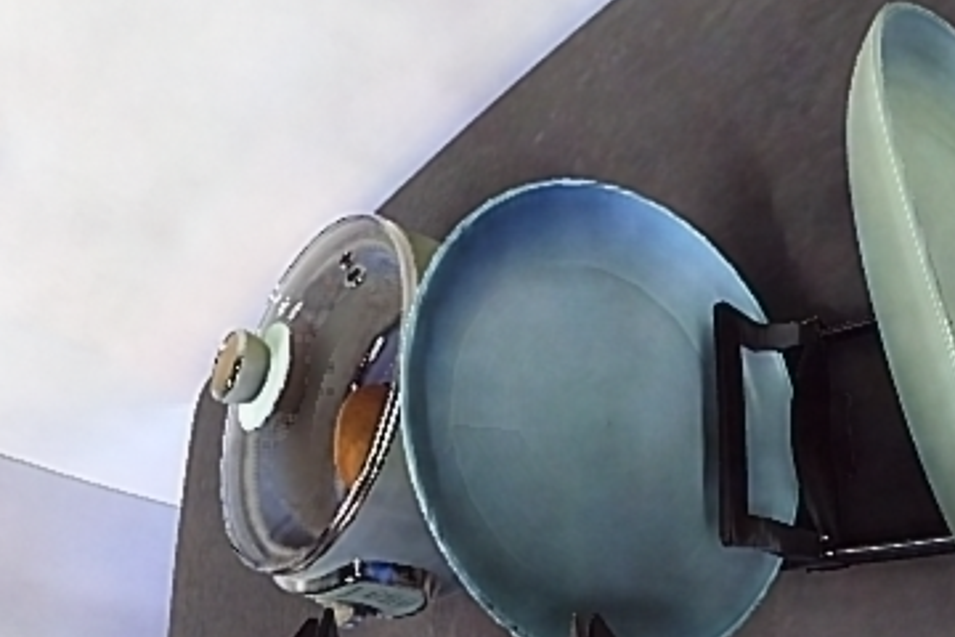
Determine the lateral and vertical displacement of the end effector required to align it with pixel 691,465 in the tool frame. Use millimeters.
right 98 millimeters and down 91 millimeters
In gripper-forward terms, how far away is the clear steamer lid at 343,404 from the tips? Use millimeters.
217 millimeters
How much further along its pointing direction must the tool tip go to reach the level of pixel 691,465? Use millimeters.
161 millimeters
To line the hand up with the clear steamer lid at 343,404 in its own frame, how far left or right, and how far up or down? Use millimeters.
left 65 millimeters and down 94 millimeters
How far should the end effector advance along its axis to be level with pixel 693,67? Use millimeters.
406 millimeters
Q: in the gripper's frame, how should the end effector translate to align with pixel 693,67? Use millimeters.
right 156 millimeters and up 63 millimeters
